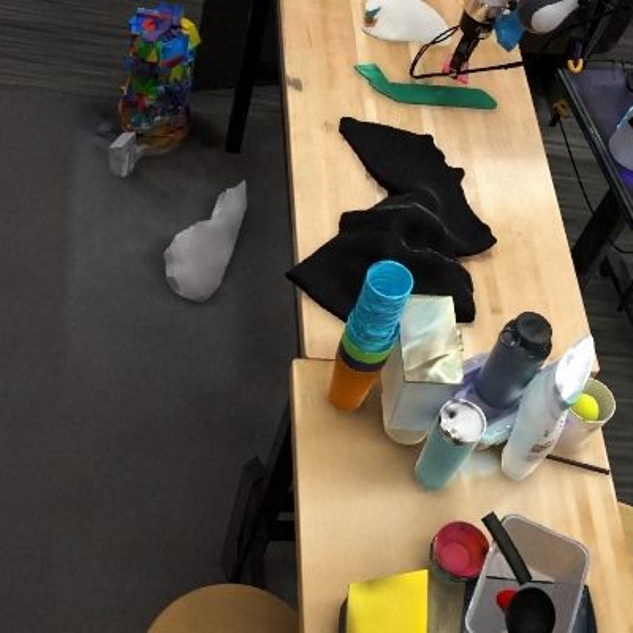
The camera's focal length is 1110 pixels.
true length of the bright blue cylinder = 0.5 ft
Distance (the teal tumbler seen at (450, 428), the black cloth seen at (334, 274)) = 1.6 ft
